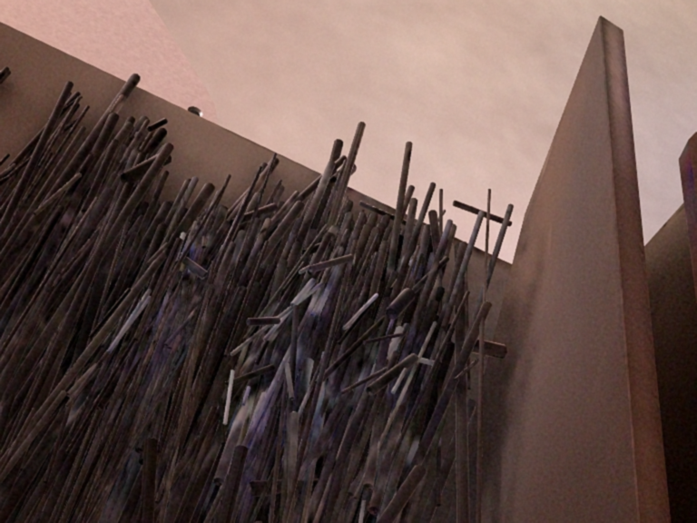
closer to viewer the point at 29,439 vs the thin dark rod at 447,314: The point at 29,439
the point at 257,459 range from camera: 397 millimeters
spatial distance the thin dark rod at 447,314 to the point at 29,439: 147 millimeters
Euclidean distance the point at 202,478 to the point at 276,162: 166 millimeters
